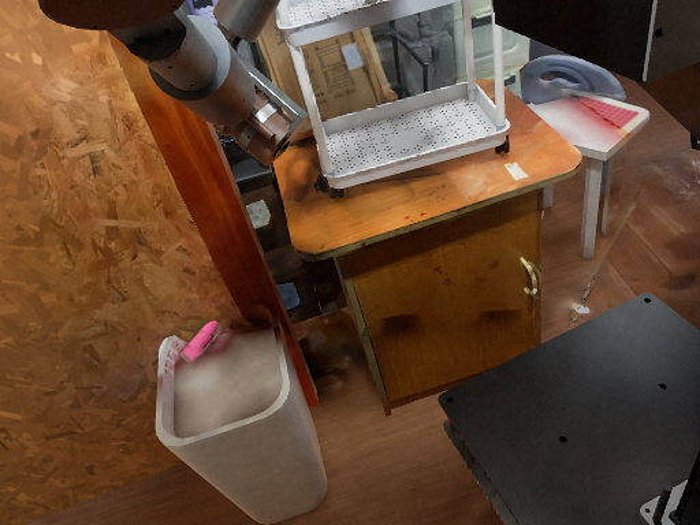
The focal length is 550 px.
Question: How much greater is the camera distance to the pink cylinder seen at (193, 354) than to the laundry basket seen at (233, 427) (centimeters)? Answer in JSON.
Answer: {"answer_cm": 17.9}

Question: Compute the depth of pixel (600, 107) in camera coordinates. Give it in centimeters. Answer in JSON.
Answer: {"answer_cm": 149.2}

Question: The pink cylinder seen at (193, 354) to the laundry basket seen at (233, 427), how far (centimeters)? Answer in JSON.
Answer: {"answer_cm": 23.9}

